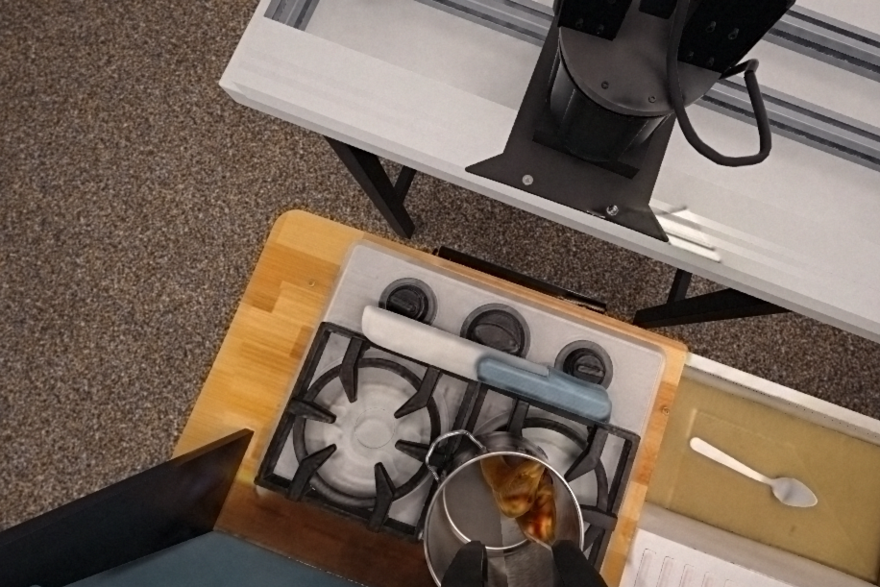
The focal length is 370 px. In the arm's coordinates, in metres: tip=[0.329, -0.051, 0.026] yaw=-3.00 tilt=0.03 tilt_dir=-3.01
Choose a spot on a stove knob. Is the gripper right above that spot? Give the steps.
Stove knob: pixel (489, 323)
Spot straight below the gripper: (508, 513)
Error right in the image: about -0.011 m
Error up in the image: about 0.123 m
Image right, in the arm's axes = (cos(yaw), sin(yaw)) = (cos(-3.00), sin(-3.00)) = (-0.990, -0.141)
Image up, in the arm's axes = (-sin(yaw), cos(yaw)) = (0.141, -0.990)
Move = error right * image right + error up * image up = -0.011 * (-0.990, -0.141) + 0.123 * (0.141, -0.990) = (0.028, -0.120) m
Goal = tip + move = (0.329, -0.051) + (0.028, -0.120) = (0.357, -0.171) m
Distance to move = sqrt(0.028^2 + (-0.120)^2) = 0.123 m
Lined up (within 0.02 m)? 0.123 >= 0.02, so no
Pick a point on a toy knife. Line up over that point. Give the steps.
Toy knife: pixel (379, 326)
Spot straight below the gripper: (508, 513)
Error right in the image: about -0.095 m
Error up in the image: about 0.121 m
Image right, in the arm's axes = (cos(yaw), sin(yaw)) = (cos(-3.00), sin(-3.00)) = (-0.990, -0.141)
Image up, in the arm's axes = (-sin(yaw), cos(yaw)) = (0.141, -0.990)
Move = error right * image right + error up * image up = -0.095 * (-0.990, -0.141) + 0.121 * (0.141, -0.990) = (0.111, -0.106) m
Goal = tip + move = (0.329, -0.051) + (0.111, -0.106) = (0.440, -0.157) m
Distance to move = sqrt(0.111^2 + (-0.106)^2) = 0.153 m
Lined up before moving (within 0.02 m)? 0.153 >= 0.02, so no
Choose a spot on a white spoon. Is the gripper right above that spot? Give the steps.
White spoon: pixel (800, 498)
Spot straight below the gripper: (508, 513)
Error right in the image: about 0.322 m
Error up in the image: about -0.057 m (measured parallel to the ground, though from here the point appears above the landing spot)
Image right, in the arm's axes = (cos(yaw), sin(yaw)) = (cos(-3.00), sin(-3.00)) = (-0.990, -0.141)
Image up, in the arm's axes = (-sin(yaw), cos(yaw)) = (0.141, -0.990)
Move = error right * image right + error up * image up = 0.322 * (-0.990, -0.141) + (-0.057) * (0.141, -0.990) = (-0.327, 0.011) m
Goal = tip + move = (0.329, -0.051) + (-0.327, 0.011) = (0.002, -0.040) m
Distance to move = sqrt((-0.327)^2 + 0.011^2) = 0.327 m
Lined up (within 0.02 m)? 0.327 >= 0.02, so no
